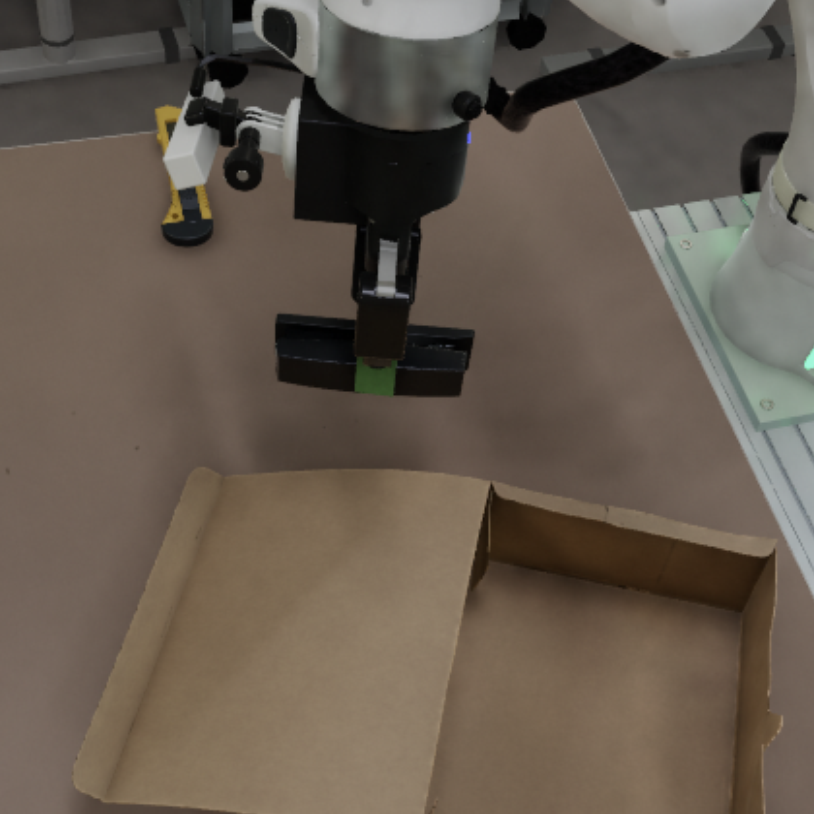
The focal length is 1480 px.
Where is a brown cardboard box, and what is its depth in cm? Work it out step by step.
Location: (293, 605)
Edge pixels: (129, 624), (763, 755)
Span in pixels = sqrt((763 - 129)^2 + (755 - 624)^2) = 647 px
Physical span ≈ 38.8 cm
Distance = focal length * physical span / span in pixels = 1480 * 38.8 / 647 = 88.8 cm
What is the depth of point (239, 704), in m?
0.830
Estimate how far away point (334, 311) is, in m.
1.093
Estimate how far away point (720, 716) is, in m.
0.932
